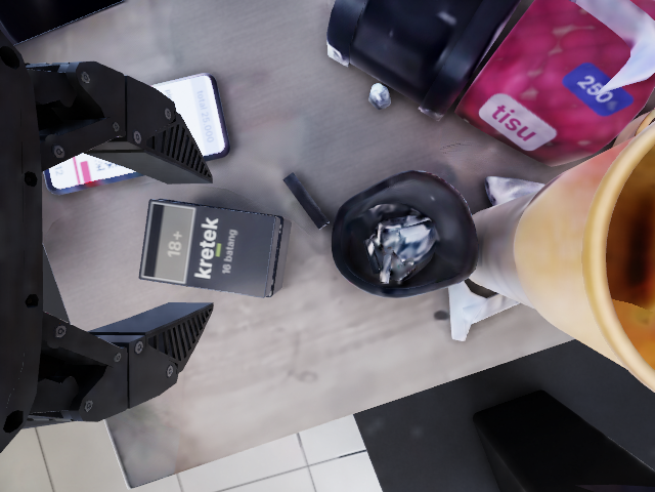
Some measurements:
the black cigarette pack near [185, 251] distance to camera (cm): 21.9
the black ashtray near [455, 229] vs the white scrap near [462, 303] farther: white scrap
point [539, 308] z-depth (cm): 14.5
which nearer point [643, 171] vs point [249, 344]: point [643, 171]
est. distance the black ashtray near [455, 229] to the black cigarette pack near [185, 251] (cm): 18.2
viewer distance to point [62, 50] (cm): 28.1
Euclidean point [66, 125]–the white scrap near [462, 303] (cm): 26.1
